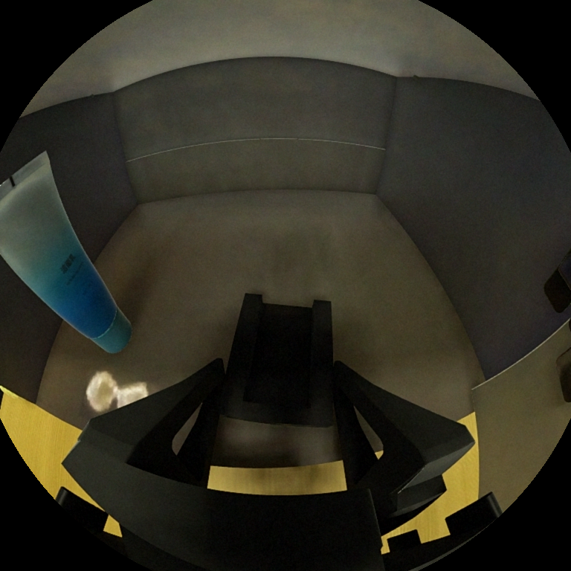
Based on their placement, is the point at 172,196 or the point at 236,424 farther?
the point at 172,196

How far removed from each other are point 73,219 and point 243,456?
260 millimetres

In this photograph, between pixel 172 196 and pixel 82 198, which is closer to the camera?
pixel 82 198

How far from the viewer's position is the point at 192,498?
2.4 cm

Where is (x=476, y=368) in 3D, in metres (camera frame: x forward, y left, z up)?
(0.114, -0.149, -0.065)

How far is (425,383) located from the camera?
113mm

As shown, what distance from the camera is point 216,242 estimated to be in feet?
0.657

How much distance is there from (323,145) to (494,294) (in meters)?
0.250

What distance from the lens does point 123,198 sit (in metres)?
0.227

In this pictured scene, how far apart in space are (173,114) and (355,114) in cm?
23.0

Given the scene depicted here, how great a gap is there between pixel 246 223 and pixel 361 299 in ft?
0.464

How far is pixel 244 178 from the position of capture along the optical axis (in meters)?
0.266

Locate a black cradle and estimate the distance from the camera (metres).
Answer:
(262, 376), 0.114 metres

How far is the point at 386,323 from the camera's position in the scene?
145 mm

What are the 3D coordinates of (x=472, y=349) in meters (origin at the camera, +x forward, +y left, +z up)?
(0.125, -0.153, -0.053)

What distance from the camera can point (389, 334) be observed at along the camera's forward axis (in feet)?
0.455

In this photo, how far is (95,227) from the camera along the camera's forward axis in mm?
179

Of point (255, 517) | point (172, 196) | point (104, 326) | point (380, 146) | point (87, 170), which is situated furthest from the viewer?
point (172, 196)
